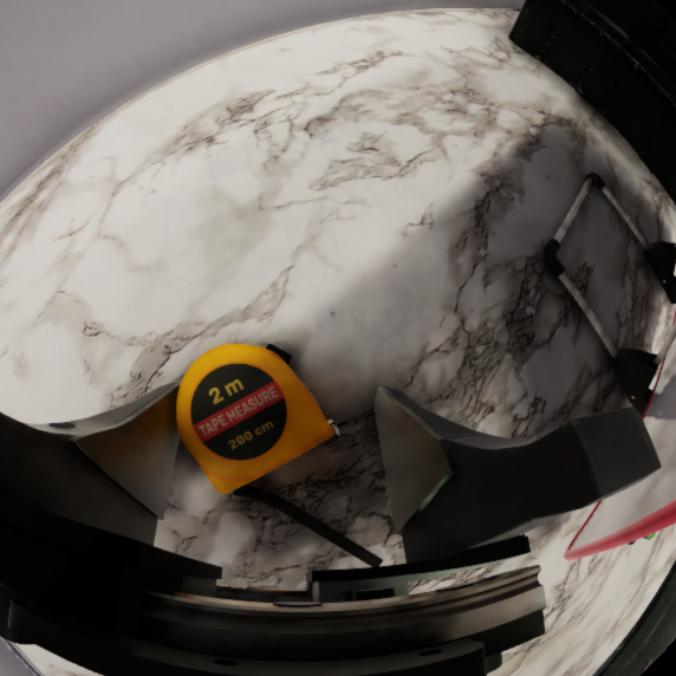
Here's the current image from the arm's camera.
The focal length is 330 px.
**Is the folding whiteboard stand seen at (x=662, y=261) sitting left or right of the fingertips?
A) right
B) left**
A

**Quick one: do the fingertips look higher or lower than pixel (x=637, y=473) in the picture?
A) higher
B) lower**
A

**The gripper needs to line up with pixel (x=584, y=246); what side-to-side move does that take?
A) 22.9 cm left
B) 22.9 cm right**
B

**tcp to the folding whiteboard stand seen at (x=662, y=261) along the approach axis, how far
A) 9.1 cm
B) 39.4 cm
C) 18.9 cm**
A

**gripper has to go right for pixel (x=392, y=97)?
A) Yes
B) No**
A

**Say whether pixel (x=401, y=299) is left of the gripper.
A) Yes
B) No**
B

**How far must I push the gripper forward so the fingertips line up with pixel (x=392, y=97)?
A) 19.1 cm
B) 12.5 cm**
A

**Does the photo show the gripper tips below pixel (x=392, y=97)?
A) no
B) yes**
B

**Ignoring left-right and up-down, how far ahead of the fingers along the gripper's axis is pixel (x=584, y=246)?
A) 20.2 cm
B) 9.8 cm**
B

